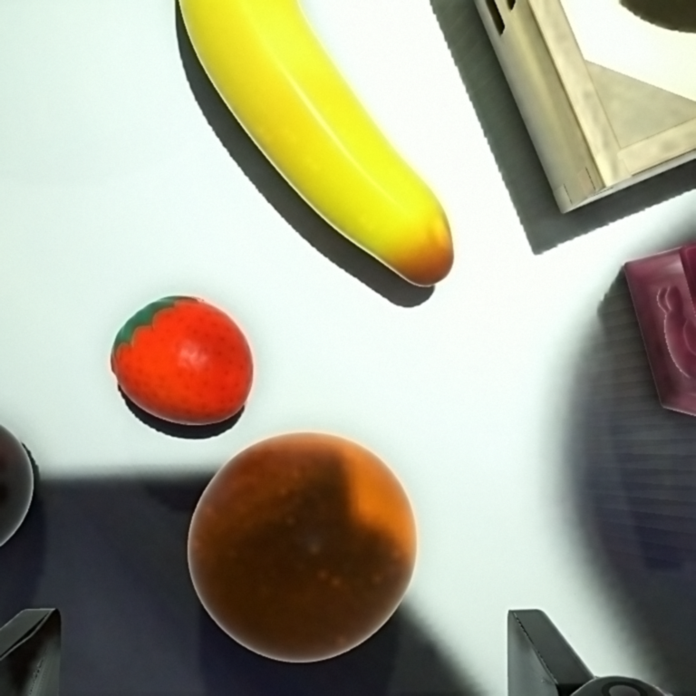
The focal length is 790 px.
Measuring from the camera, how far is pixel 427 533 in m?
0.28

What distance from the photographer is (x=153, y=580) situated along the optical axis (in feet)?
0.94

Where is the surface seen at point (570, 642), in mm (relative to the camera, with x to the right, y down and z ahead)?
(80, 105, 283)

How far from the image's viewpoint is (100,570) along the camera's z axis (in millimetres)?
288

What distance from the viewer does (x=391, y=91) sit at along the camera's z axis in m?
0.28

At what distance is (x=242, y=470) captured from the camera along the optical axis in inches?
9.22

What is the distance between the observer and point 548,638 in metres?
0.13

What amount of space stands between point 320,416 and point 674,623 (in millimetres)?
146

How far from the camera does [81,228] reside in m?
0.28

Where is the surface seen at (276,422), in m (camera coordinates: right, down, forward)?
(-0.026, 0.027, 0.284)

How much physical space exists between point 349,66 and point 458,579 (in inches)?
7.36

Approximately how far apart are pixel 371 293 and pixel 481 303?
3.9 cm

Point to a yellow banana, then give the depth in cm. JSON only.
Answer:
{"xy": [322, 138], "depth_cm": 24.0}

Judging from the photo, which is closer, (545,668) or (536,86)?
(545,668)

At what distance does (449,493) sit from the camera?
282mm

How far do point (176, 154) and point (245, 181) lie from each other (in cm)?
2.7

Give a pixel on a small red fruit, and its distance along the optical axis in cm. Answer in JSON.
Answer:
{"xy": [164, 355], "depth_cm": 24.1}

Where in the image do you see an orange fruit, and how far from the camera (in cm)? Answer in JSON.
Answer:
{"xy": [293, 554], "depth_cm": 21.5}

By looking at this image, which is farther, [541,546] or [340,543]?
[541,546]

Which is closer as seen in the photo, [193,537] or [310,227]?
[193,537]
